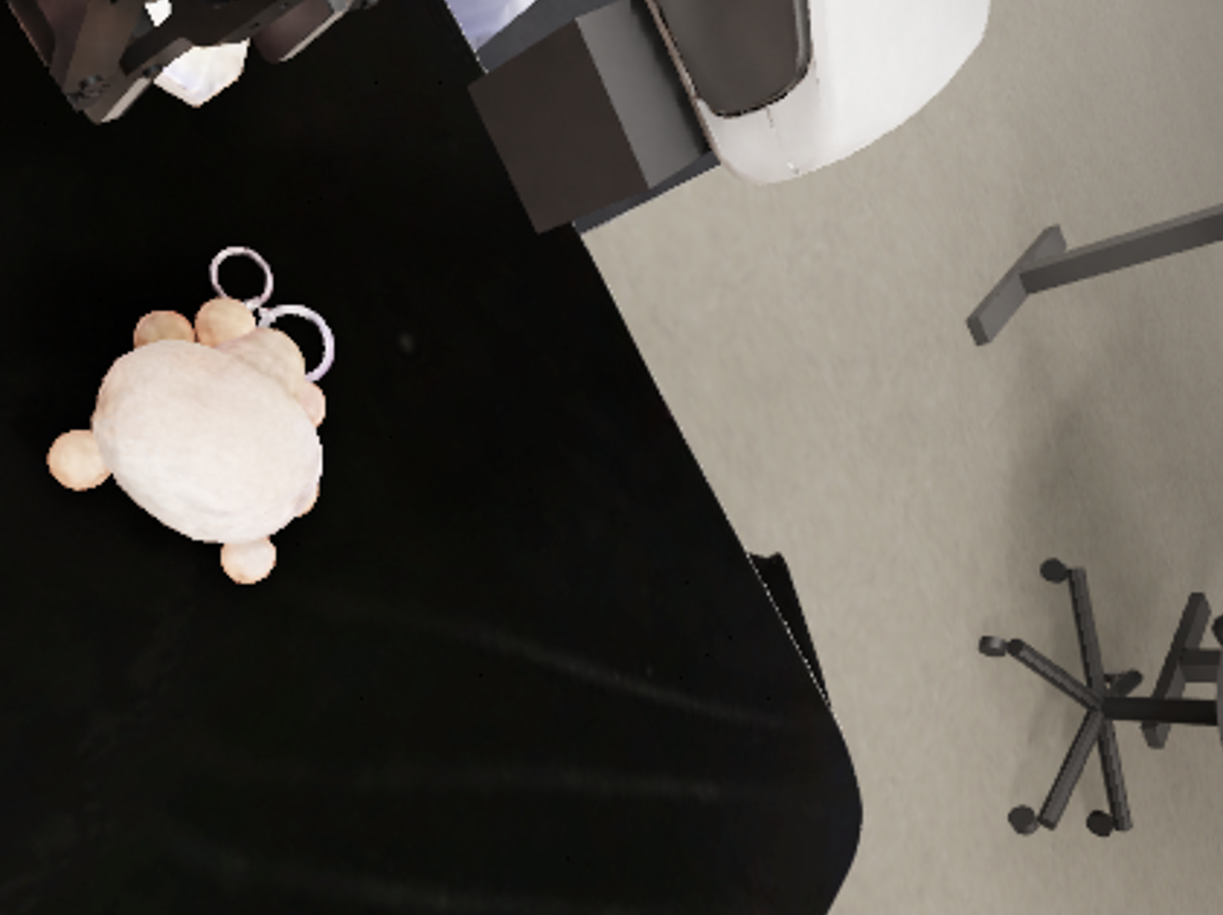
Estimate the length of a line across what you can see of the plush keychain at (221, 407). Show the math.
True size ≈ 6.5 cm
Opposite edges: (132, 351), (322, 472)
Apparent size = √((322 − 132)² + (472 − 351)²) = 225 px
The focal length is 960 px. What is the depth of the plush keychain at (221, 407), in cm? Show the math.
Distance = focal length × true size ÷ apparent size = 960 × 6.5 ÷ 225 = 27.7 cm
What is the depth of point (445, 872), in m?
0.355
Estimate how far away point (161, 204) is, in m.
0.325
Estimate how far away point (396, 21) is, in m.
0.398
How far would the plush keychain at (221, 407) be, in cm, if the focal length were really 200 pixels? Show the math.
Distance = focal length × true size ÷ apparent size = 200 × 6.5 ÷ 225 = 5.8 cm
